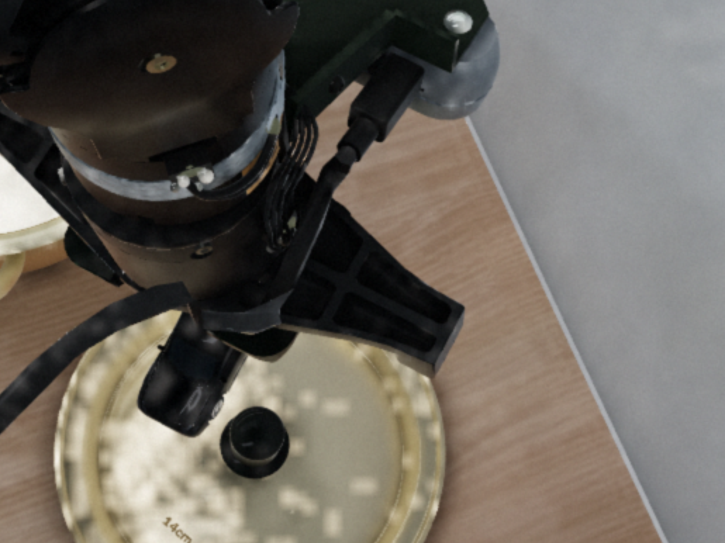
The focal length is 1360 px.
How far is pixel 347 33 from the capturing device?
0.374 metres

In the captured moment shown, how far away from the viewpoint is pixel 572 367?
617 mm

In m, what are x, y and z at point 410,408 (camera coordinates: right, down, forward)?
(0.021, 0.060, 0.594)

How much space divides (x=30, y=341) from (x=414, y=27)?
0.955ft

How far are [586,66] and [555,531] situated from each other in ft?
0.672

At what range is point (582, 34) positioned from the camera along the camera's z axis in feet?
1.690

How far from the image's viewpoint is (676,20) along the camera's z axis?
1.465 feet

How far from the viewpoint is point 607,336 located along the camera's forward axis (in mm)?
586

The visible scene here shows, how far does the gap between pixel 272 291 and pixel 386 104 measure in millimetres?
71

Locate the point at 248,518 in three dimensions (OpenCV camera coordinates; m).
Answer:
(-0.047, 0.102, 0.564)

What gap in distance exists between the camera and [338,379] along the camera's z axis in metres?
0.593

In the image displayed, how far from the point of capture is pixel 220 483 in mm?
566

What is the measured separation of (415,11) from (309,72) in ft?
0.126

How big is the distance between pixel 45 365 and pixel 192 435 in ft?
0.703

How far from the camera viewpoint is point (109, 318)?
0.269 m

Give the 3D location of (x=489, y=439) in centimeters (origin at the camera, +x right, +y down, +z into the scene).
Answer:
(5.6, 7.5, 60.1)

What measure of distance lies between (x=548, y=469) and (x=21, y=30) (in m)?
0.403

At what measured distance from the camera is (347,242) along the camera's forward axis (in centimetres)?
40.1
